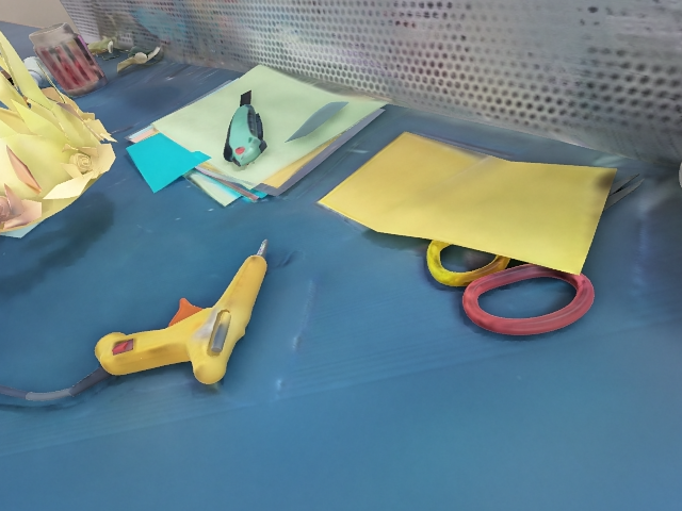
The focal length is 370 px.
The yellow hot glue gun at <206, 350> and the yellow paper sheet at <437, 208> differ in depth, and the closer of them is the yellow hot glue gun.
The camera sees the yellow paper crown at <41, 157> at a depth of 33.7 centimeters.
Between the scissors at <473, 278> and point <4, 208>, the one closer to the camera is the scissors at <473, 278>.
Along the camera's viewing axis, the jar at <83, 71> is 79.0 centimeters out.
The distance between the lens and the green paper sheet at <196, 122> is 55.9 centimeters.
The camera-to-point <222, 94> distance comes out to 62.3 centimeters.
